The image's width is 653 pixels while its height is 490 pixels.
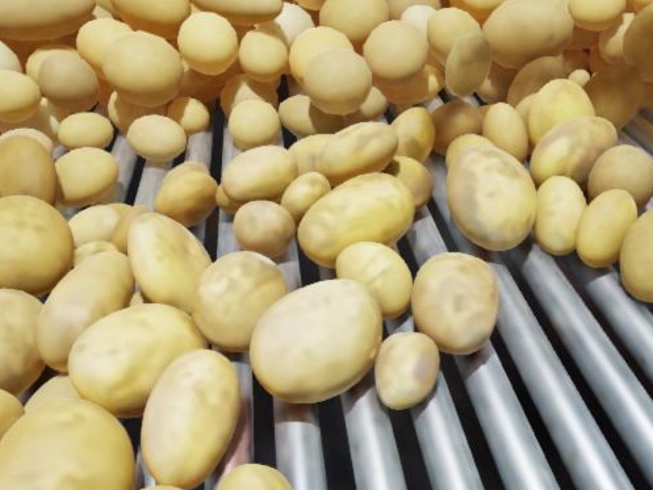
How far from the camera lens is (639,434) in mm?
226

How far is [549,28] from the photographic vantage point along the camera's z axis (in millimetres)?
410

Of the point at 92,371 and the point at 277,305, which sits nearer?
the point at 92,371

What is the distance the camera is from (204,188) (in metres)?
0.343

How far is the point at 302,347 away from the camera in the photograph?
22.7cm

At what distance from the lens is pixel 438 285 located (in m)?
0.252

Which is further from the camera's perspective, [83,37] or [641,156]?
[83,37]

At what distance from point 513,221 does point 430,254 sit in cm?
5.4

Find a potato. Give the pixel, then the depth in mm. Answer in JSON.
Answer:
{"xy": [397, 361], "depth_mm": 239}

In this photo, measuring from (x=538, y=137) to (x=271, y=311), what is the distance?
242 mm

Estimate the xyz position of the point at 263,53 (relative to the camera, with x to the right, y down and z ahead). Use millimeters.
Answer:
(-50, -153, 436)

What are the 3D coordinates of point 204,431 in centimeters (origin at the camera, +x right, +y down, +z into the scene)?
(-4.8, 7.3, 21.0)

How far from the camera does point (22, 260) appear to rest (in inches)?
10.80

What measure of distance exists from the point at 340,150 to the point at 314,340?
0.139m

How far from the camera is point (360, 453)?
227 millimetres

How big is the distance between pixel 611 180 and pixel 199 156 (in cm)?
30.2

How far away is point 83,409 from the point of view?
206 millimetres

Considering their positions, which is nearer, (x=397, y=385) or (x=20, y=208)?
(x=397, y=385)
